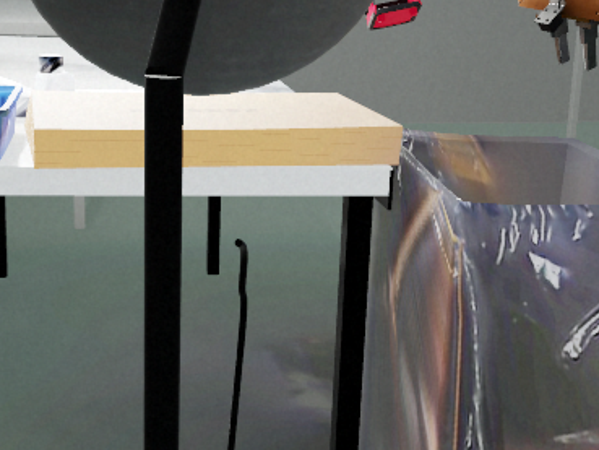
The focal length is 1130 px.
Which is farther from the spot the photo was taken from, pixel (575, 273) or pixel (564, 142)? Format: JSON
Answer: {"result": "pixel (564, 142)"}
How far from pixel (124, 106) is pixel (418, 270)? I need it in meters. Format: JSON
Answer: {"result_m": 0.49}
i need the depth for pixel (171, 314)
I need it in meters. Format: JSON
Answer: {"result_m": 1.27}
